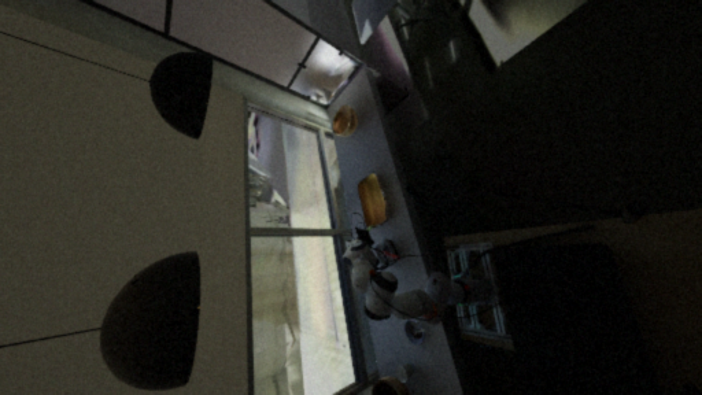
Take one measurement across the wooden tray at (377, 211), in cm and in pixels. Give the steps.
True size ≈ 44.7 cm
Edge pixels: (367, 175), (378, 226)
Size in the image = √((378 - 367)² + (226 - 175)²) = 52 px
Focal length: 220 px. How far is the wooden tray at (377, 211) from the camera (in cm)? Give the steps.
Depth = focal length · true size / size in the image = 220 · 44.7 / 52 = 189.1 cm
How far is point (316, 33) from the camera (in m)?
1.87
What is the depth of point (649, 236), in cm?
88.8
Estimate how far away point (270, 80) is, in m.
2.18
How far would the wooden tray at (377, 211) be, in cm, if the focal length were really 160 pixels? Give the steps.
Depth = focal length · true size / size in the image = 160 · 44.7 / 52 = 137.5 cm
